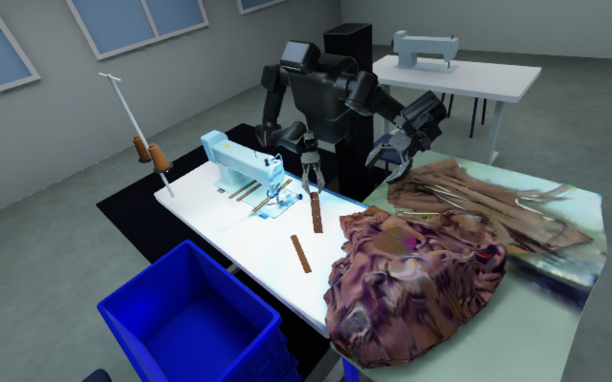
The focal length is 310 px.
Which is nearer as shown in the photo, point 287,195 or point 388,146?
point 388,146

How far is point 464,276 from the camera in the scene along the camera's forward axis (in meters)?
0.900

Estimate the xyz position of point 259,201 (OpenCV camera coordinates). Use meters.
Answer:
(-0.217, 0.047, 1.462)

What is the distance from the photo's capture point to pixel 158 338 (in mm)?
1432

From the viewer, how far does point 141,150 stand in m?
1.460

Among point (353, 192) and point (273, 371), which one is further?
point (353, 192)

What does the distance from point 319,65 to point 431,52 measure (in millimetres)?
1487

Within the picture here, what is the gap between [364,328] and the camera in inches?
32.67

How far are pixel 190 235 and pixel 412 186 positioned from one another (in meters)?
1.794

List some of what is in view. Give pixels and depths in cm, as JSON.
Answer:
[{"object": "crumpled brown fabric", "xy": [492, 263], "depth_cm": 93.3}, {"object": "brown zipper strip", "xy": [315, 202], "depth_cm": 125.3}, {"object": "light-blue sewing machine", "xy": [235, 163], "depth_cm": 141.8}]

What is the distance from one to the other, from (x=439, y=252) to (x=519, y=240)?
1.410ft

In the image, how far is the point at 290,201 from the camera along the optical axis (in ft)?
4.685

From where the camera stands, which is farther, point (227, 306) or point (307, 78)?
point (227, 306)

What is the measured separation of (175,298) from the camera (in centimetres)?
147.4

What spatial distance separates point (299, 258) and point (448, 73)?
1.940 metres

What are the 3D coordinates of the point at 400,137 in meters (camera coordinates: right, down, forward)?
(0.309, -0.177, 1.026)

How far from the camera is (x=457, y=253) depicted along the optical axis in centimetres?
94.6

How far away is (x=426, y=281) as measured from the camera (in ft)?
2.785
